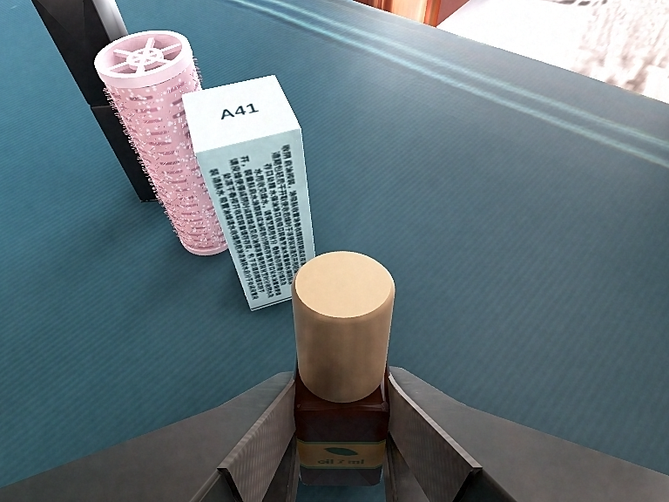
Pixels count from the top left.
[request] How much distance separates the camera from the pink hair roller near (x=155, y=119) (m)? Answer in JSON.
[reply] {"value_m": 0.115}
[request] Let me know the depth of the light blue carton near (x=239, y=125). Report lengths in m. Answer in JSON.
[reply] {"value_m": 0.097}
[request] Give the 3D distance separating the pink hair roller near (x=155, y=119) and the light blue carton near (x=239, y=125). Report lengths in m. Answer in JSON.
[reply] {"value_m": 0.032}
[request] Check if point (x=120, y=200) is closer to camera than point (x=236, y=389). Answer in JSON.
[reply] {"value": false}
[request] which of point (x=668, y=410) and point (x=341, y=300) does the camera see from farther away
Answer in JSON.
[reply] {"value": "point (x=668, y=410)"}
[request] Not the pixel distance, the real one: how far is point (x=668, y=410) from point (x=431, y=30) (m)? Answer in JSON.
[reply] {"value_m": 0.220}
